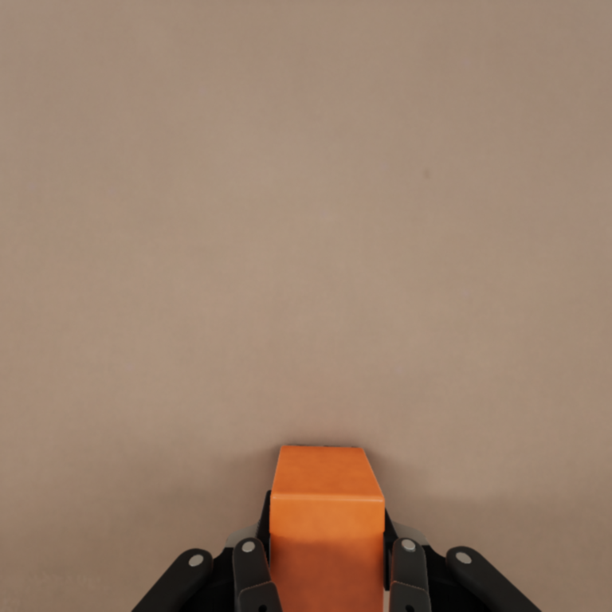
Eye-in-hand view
In this image, the depth of the surface at (x=338, y=581) is roughly 11.9cm.
In this image, the depth of the surface at (x=79, y=382) is roughly 17.7cm.
In this image, the depth of the surface at (x=36, y=47) is roughly 19.0cm.
In this image, the depth of the surface at (x=81, y=421) is roughly 17.6cm.
In this image, the depth of the surface at (x=581, y=523) is roughly 16.8cm.
In this image, the depth of the surface at (x=177, y=260) is roughly 18.0cm.
